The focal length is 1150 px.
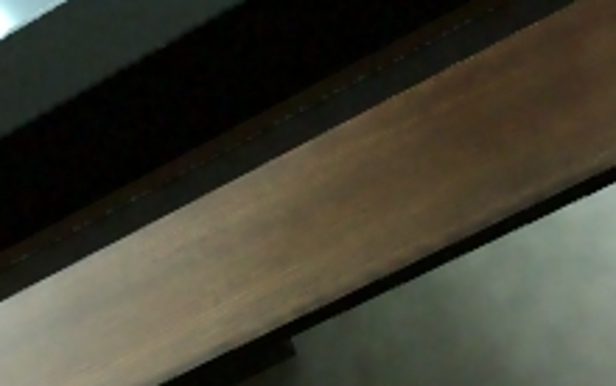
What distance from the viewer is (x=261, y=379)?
154.8 cm

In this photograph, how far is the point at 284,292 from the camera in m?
0.759

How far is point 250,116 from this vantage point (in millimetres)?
351

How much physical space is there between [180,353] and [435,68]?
0.448 m

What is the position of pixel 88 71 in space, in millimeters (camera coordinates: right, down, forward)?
(-74, -41, 379)

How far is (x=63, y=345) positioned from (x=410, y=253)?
25.4cm

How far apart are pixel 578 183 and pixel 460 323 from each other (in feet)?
2.576

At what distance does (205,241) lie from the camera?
791 millimetres

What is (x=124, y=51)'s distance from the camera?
37.6 cm

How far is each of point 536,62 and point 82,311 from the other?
35.1cm

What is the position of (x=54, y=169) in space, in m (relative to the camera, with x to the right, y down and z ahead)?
(-0.083, -0.008, 0.370)

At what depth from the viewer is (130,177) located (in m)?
0.358

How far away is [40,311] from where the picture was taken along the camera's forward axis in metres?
0.818

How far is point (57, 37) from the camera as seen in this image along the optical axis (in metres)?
0.389

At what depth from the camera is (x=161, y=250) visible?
801 mm

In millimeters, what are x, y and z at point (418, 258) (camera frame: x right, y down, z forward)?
(68, 41, 736)
